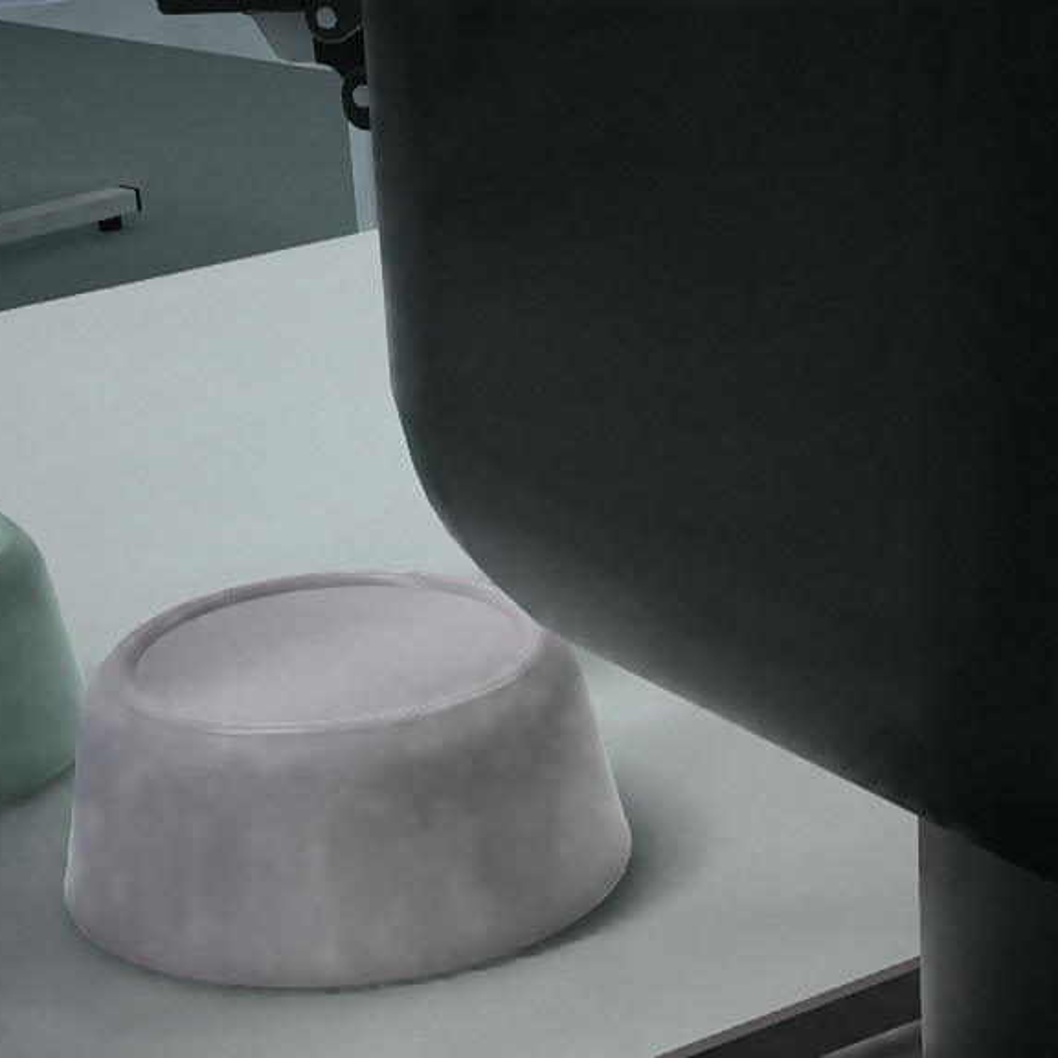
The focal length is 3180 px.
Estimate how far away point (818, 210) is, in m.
0.279
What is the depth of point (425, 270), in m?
0.342
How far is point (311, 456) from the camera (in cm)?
91.8
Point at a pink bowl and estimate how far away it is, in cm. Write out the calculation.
Position in the image: (338, 796)
Edge pixels: (73, 798), (607, 760)
Size in the image = sqrt((607 - 73)^2 + (798 - 760)^2) = 535 px
Real size: about 10.5 cm
Depth = focal length * real size / size in the image = 3180 * 10.5 / 535 = 62.4 cm
